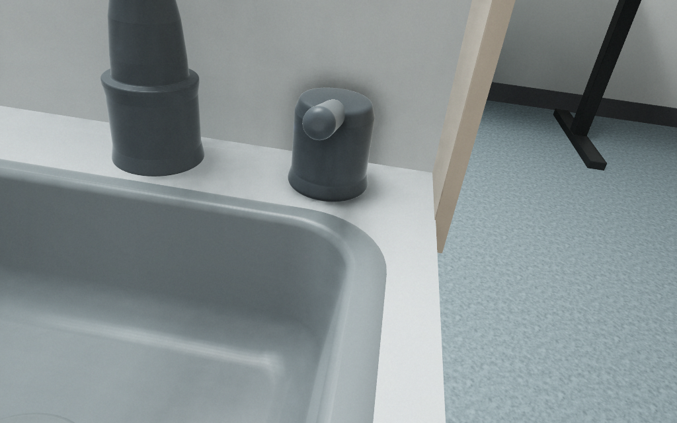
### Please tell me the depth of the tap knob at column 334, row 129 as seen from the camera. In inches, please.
6.8

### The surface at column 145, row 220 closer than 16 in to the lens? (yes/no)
Yes.

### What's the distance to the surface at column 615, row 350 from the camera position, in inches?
47.2

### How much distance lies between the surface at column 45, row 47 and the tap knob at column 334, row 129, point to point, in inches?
7.0

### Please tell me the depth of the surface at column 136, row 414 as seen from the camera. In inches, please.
7.6

